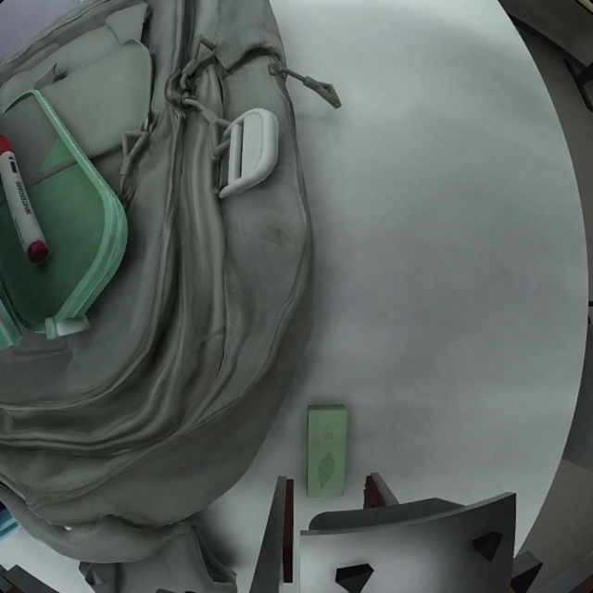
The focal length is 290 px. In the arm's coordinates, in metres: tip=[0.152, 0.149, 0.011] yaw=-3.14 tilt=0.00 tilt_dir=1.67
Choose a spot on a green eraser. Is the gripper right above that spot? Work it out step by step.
Green eraser: pixel (321, 422)
Spot straight below the gripper: (322, 465)
Offset right in the picture ~ -0.001 m
Offset up in the picture ~ 0.025 m
Picture right, in the arm's axes = (cos(yaw), sin(yaw)) = (cos(-3.14), sin(-3.14)) = (-1.000, -0.002)
Picture up, in the arm's axes = (-sin(yaw), cos(yaw)) = (0.002, -1.000)
Move = offset right * picture right + offset up * picture up = -0.001 * (-1.000, -0.002) + 0.025 * (0.002, -1.000) = (0.001, -0.025) m
Goal = tip + move = (0.152, 0.149) + (0.001, -0.025) = (0.153, 0.124) m
Length of the move = sqrt(0.001**2 + (-0.025)**2) = 0.025 m
Lined up (within 0.02 m)? 0.025 >= 0.02, so no
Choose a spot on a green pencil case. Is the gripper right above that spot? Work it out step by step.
Green pencil case: pixel (83, 208)
Spot straight below the gripper: (322, 465)
Offset right in the picture ~ -0.132 m
Offset up in the picture ~ 0.135 m
Picture right, in the arm's axes = (cos(yaw), sin(yaw)) = (cos(-3.14), sin(-3.14)) = (-1.000, -0.002)
Picture up, in the arm's axes = (-sin(yaw), cos(yaw)) = (0.002, -1.000)
Move = offset right * picture right + offset up * picture up = -0.132 * (-1.000, -0.002) + 0.135 * (0.002, -1.000) = (0.132, -0.135) m
Goal = tip + move = (0.152, 0.149) + (0.132, -0.135) = (0.284, 0.014) m
Length of the move = sqrt(0.132**2 + (-0.135)**2) = 0.189 m
Lined up (within 0.02 m)? 0.189 >= 0.02, so no
